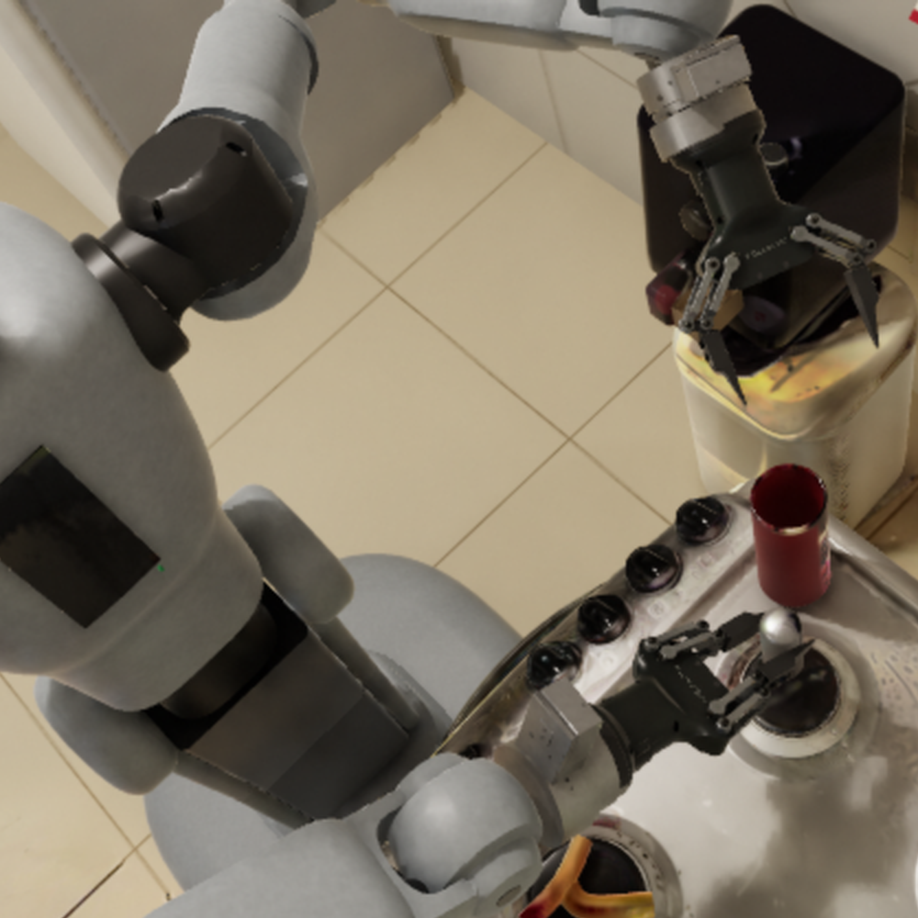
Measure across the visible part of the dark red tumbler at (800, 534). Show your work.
Real span ≈ 5.5 cm
Edge pixels: (753, 536), (827, 533)
Span in the image = √((827 - 753)² + (536 - 533)²) = 74 px
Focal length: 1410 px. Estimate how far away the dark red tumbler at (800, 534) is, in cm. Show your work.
Distance = focal length · real span / span in the image = 1410 · 5.5 / 74 = 104.8 cm
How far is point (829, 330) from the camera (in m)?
1.785
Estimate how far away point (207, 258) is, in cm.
91.5
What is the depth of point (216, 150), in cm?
89.5
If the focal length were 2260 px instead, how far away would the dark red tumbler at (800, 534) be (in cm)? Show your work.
Distance = focal length · real span / span in the image = 2260 · 5.5 / 74 = 168.0 cm
